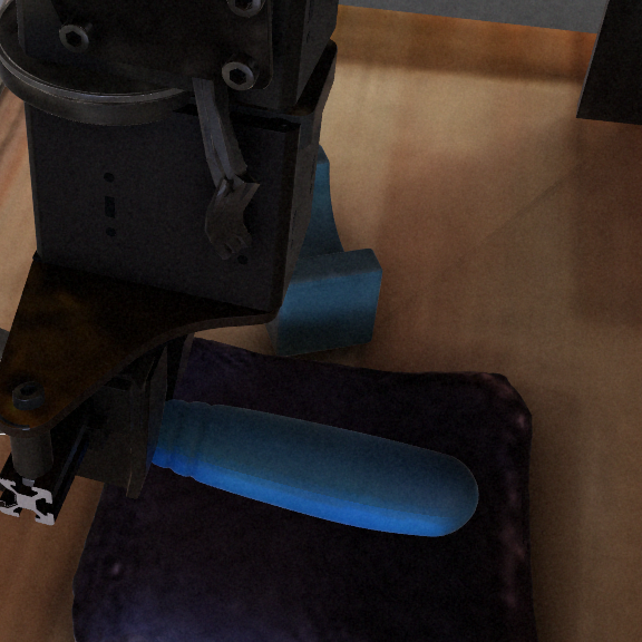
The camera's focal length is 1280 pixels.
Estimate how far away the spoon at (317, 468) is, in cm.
28.1
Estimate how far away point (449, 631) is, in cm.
28.7
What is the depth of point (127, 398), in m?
0.23
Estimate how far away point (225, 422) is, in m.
0.28
